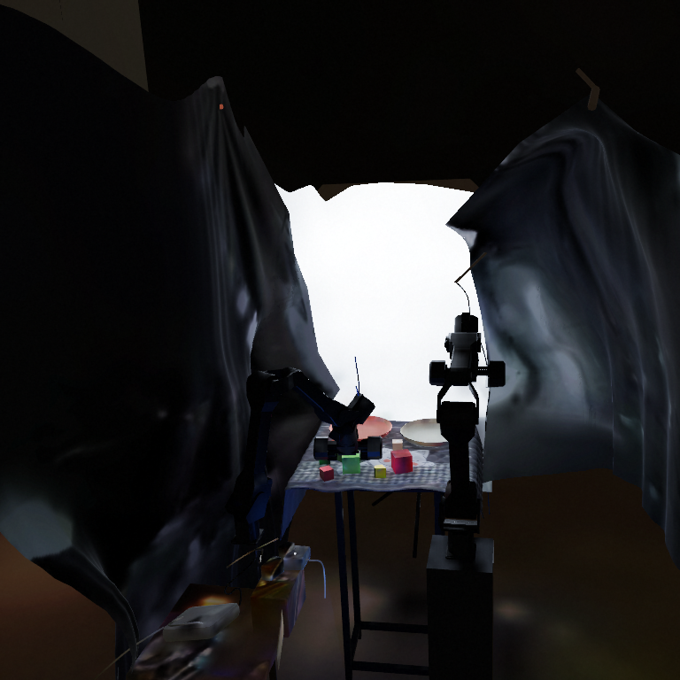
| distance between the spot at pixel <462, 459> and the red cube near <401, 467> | 1.7 ft |
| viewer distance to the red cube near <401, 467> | 6.7 ft |
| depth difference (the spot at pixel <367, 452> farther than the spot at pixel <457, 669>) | 1.1 ft |
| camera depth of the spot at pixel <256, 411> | 5.6 ft |
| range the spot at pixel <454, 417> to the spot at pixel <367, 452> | 1.9 ft |
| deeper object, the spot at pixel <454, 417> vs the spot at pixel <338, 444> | The spot at pixel <338, 444> |
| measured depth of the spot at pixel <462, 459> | 5.0 ft |
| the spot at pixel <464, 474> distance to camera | 5.1 ft |
